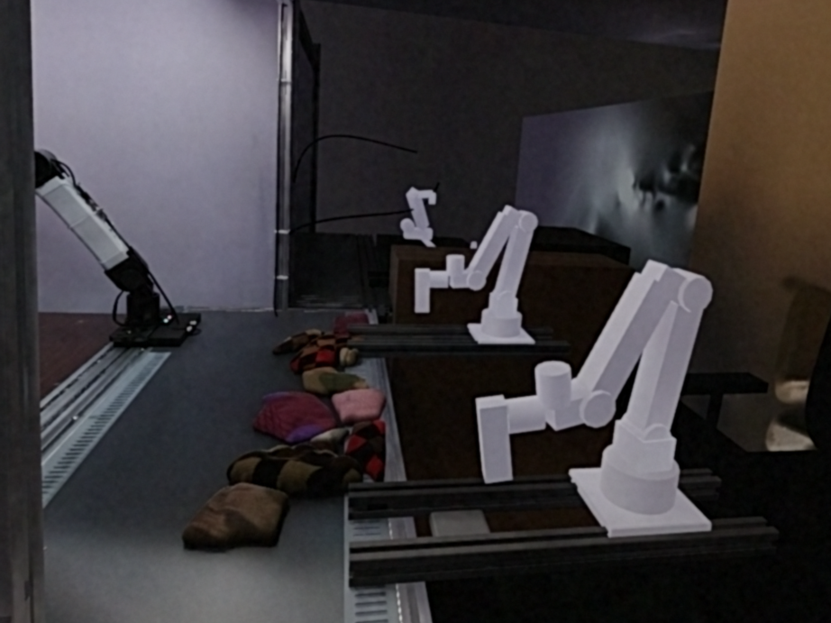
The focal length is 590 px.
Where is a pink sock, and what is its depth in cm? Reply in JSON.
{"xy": [348, 411], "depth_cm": 90.4}
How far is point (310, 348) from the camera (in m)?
1.144
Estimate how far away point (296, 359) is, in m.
1.106
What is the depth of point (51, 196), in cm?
110.7
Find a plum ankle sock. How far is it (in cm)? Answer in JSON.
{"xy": [305, 416], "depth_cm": 89.3}
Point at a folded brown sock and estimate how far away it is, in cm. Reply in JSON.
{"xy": [250, 513], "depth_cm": 63.4}
